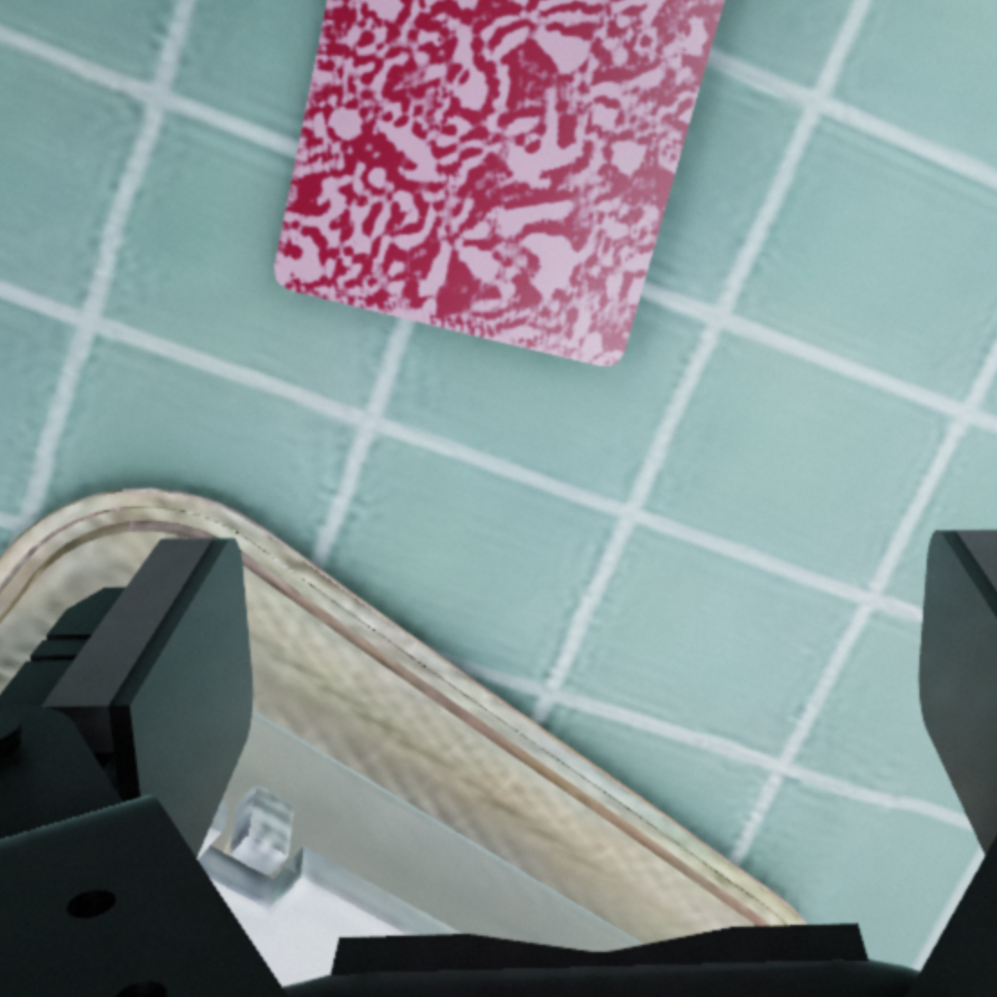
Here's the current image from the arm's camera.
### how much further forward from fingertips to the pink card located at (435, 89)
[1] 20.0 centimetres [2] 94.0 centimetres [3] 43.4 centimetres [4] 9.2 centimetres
[4]

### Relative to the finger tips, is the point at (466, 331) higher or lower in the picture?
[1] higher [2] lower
[1]

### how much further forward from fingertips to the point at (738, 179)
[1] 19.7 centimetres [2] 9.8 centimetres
[2]

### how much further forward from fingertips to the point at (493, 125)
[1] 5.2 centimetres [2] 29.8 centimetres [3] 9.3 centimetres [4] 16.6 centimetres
[3]

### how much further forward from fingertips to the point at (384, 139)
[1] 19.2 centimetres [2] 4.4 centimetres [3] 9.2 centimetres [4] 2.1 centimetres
[3]

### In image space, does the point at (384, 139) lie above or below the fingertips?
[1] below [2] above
[2]

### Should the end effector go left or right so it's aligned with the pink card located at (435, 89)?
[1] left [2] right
[1]

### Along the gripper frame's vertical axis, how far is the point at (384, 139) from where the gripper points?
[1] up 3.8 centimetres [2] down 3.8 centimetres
[1]

